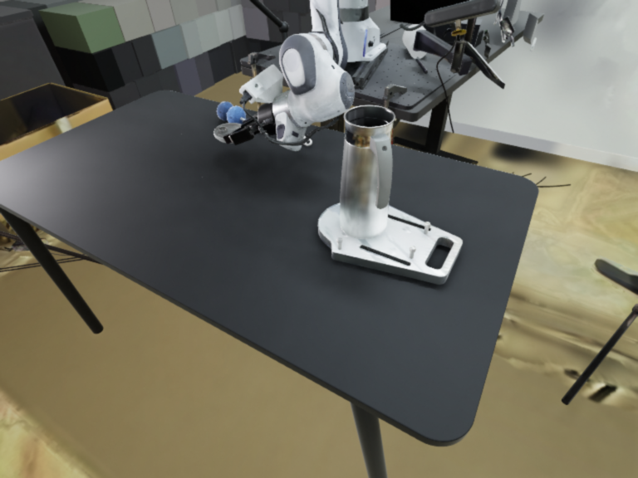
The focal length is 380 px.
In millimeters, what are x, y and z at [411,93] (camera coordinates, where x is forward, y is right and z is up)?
(1068, 263, 414)

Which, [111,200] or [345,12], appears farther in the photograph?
[345,12]

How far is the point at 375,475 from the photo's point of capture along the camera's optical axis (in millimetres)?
711

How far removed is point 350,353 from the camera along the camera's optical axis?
22.76 inches

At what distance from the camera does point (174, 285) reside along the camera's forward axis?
690 mm

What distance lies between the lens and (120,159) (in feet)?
3.374

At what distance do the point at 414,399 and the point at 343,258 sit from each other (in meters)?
0.279

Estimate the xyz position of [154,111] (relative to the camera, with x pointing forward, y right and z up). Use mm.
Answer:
(1254, -550, 425)

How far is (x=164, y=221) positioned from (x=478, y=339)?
0.662 m

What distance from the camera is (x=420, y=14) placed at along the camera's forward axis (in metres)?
1.552

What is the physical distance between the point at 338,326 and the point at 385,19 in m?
1.556

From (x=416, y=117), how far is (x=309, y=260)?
544mm

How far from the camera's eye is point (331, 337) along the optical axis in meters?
0.599

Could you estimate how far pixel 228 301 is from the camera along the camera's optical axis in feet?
2.159

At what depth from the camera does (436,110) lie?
7.085 feet

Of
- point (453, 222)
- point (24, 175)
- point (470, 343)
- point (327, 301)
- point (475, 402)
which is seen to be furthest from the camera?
point (24, 175)

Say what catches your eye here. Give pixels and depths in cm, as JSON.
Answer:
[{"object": "white plate", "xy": [393, 247], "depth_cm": 71.2}, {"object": "silver flask", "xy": [373, 204], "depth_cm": 67.5}]

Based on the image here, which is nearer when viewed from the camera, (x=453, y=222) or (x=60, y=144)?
(x=453, y=222)
